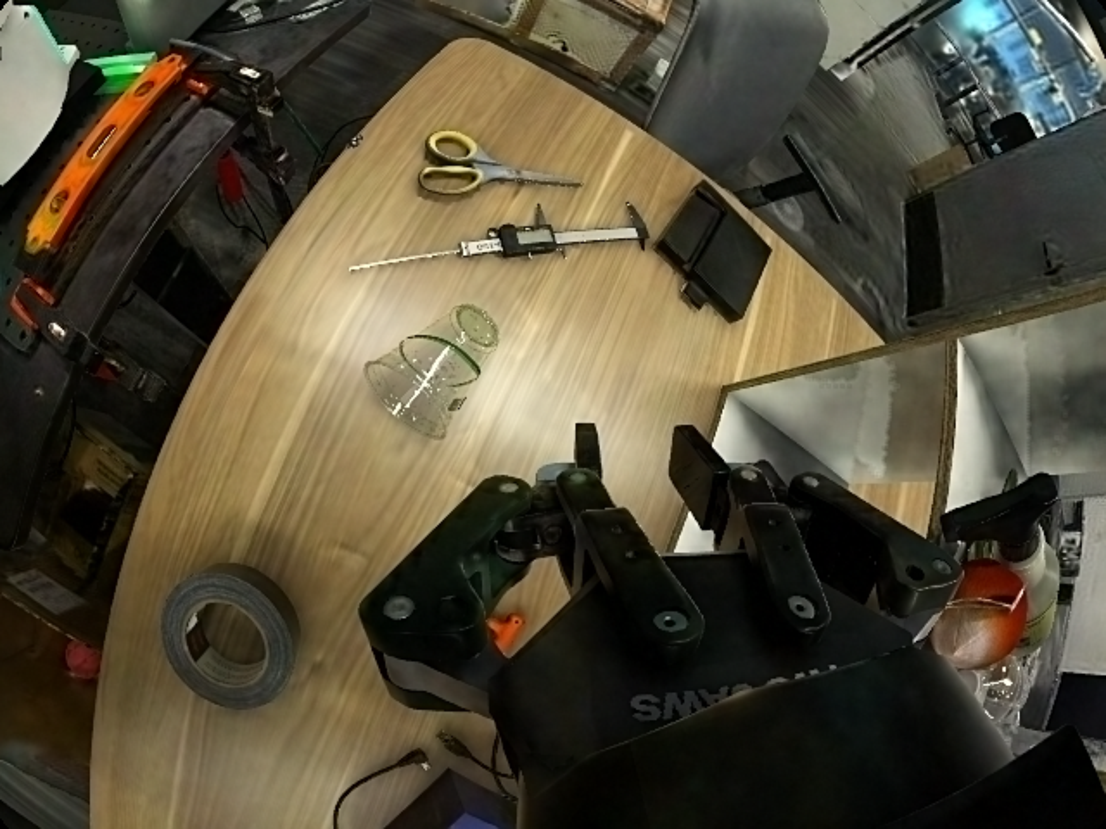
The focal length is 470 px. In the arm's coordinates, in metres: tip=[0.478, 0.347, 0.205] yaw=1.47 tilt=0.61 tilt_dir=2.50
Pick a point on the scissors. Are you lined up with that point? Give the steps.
Scissors: pixel (493, 173)
Spot straight below the gripper: (470, 462)
Gap right in the picture ≈ 0.007 m
Gap up in the picture ≈ 0.316 m
Picture right, in the arm's axes = (cos(yaw), sin(yaw)) = (cos(1.47), sin(1.47)) = (0.101, 0.995)
Picture up, in the arm's axes = (-sin(yaw), cos(yaw)) = (-0.995, 0.101)
Move = gap right × picture right + gap up × picture up = 0.007 × (0.101, 0.995) + 0.316 × (-0.995, 0.101) = (-0.314, 0.039) m
New position = tip + move = (0.478, 0.347) + (-0.314, 0.039) = (0.164, 0.386) m
Length of the move = √((-0.314)² + 0.039²) = 0.316 m
Lined up (within 0.02 m)? 0.316 ≥ 0.02, so no
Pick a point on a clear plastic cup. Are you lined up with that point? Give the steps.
Clear plastic cup: pixel (419, 365)
Spot straight below the gripper: (470, 462)
Gap right in the picture ≈ -0.061 m
Gap up in the picture ≈ 0.073 m
Picture right, in the arm's axes = (cos(yaw), sin(yaw)) = (cos(1.47), sin(1.47)) = (0.101, 0.995)
Picture up, in the arm's axes = (-sin(yaw), cos(yaw)) = (-0.995, 0.101)
Move = gap right × picture right + gap up × picture up = -0.061 × (0.101, 0.995) + 0.073 × (-0.995, 0.101) = (-0.079, -0.053) m
New position = tip + move = (0.478, 0.347) + (-0.079, -0.053) = (0.399, 0.294) m
Length of the move = √((-0.079)² + (-0.053)²) = 0.095 m
Lined up (within 0.02 m)? 0.095 ≥ 0.02, so no
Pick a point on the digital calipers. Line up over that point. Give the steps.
Digital calipers: pixel (526, 237)
Spot straight below the gripper: (470, 462)
Gap right in the picture ≈ 0.046 m
Gap up in the picture ≈ 0.237 m
Picture right, in the arm's axes = (cos(yaw), sin(yaw)) = (cos(1.47), sin(1.47)) = (0.101, 0.995)
Picture up, in the arm's axes = (-sin(yaw), cos(yaw)) = (-0.995, 0.101)
Move = gap right × picture right + gap up × picture up = 0.046 × (0.101, 0.995) + 0.237 × (-0.995, 0.101) = (-0.231, 0.070) m
New position = tip + move = (0.478, 0.347) + (-0.231, 0.070) = (0.247, 0.417) m
Length of the move = √((-0.231)² + 0.070²) = 0.241 m
Lined up before moving (within 0.02 m)? 0.241 ≥ 0.02, so no
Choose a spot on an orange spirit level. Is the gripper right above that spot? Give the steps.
Orange spirit level: pixel (76, 201)
Spot straight below the gripper: (470, 462)
Gap right in the picture ≈ -0.345 m
Gap up in the picture ≈ 0.164 m
Picture right, in the arm's axes = (cos(yaw), sin(yaw)) = (cos(1.47), sin(1.47)) = (0.101, 0.995)
Picture up, in the arm's axes = (-sin(yaw), cos(yaw)) = (-0.995, 0.101)
Move = gap right × picture right + gap up × picture up = -0.345 × (0.101, 0.995) + 0.164 × (-0.995, 0.101) = (-0.198, -0.327) m
New position = tip + move = (0.478, 0.347) + (-0.198, -0.327) = (0.280, 0.020) m
Length of the move = √((-0.198)² + (-0.327)²) = 0.382 m
Lined up (within 0.02 m)? 0.382 ≥ 0.02, so no
